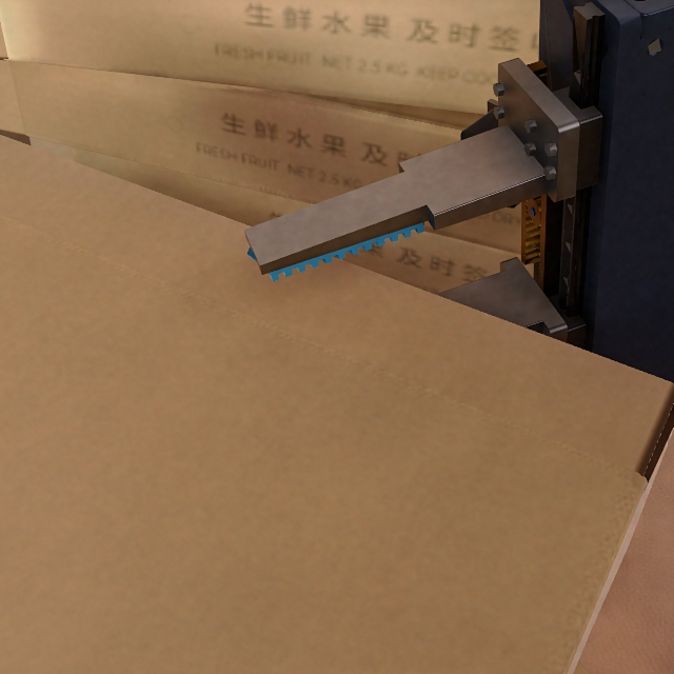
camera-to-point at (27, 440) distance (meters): 0.27
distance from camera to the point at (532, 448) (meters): 0.27
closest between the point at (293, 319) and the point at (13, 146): point at (293, 319)
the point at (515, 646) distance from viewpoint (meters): 0.23
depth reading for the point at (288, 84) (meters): 0.56
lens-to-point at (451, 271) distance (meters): 0.61
